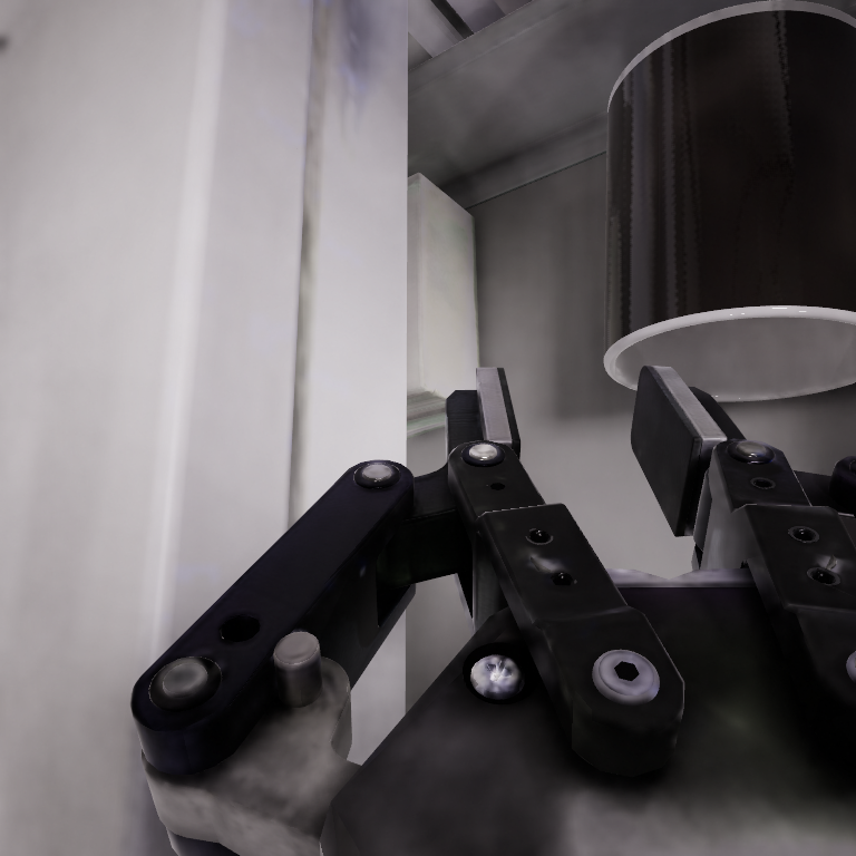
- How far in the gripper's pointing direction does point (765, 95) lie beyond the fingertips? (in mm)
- 75 millimeters.
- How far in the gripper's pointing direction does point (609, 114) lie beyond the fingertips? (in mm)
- 128 millimeters.
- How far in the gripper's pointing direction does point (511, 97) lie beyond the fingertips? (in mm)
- 209 millimeters.
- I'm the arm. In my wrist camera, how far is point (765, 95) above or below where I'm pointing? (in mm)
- 62 millimeters up.
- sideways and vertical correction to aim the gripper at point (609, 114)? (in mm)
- 31 millimeters right and 53 millimeters up.
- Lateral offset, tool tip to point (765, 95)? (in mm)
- 64 millimeters right.
